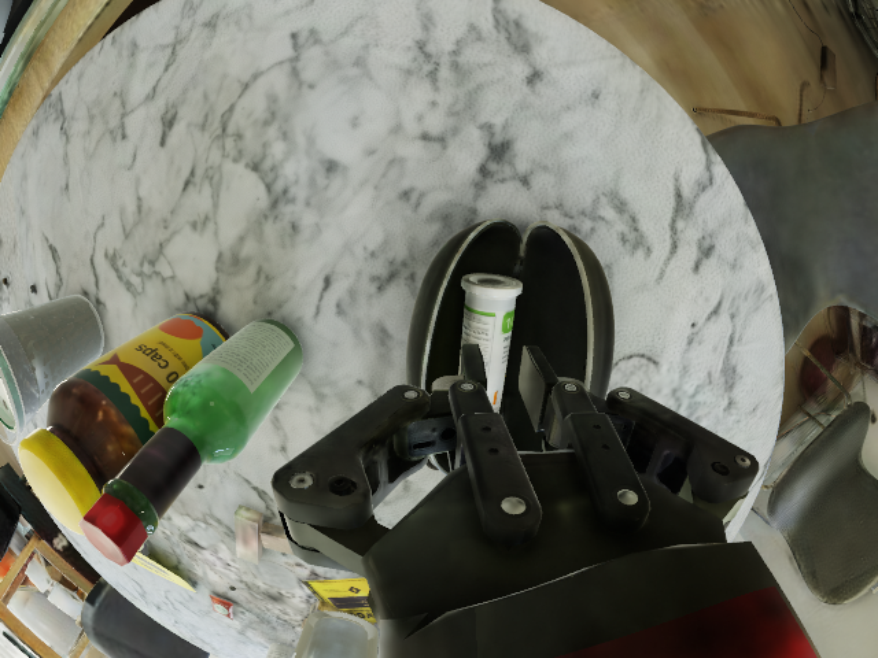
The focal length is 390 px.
[INFO] distance from fingertips to the point at <777, 373> (inches): 11.4
[INFO] the point at <416, 359> distance from lens (inches): 7.4
[INFO] required lateral move for the point at <585, 343>: right
[INFO] the point at <416, 359> left or right of hand: left
